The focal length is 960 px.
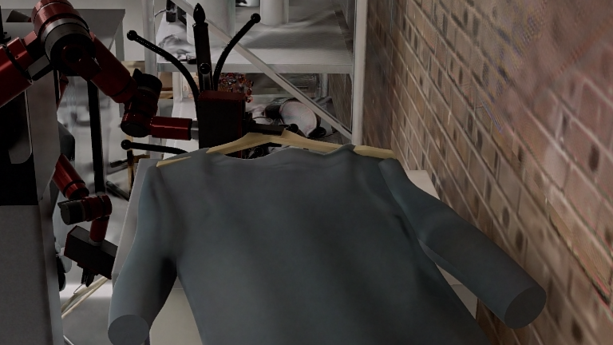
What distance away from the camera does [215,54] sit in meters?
2.736

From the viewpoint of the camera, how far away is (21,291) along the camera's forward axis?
215.3cm

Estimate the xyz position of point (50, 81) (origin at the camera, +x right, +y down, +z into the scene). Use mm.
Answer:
(-573, -203, 2144)

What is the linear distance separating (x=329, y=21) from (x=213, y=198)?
1.624 meters

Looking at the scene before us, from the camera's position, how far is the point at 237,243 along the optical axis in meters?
1.429

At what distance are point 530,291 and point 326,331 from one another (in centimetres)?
27.4

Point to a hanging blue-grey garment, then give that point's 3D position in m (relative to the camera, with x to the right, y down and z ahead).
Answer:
(320, 238), at (0.021, 0.100, 1.458)

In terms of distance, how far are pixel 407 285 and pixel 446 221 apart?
0.122m

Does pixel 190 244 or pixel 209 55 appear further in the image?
pixel 209 55

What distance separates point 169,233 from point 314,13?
190.0 centimetres

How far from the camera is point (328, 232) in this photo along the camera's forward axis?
1.488 m

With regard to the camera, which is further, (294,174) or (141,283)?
(294,174)

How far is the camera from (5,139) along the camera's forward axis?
187.8 cm

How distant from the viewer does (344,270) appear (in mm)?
1376

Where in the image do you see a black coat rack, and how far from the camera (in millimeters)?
[199,26], 1996 millimeters

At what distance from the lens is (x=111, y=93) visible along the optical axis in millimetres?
1796

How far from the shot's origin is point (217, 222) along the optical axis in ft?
4.923

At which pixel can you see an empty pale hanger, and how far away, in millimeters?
[100, 283], 2804 millimeters

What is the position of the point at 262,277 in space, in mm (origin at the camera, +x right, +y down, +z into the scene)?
(-61, 147, 1338)

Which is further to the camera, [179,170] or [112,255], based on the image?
[112,255]
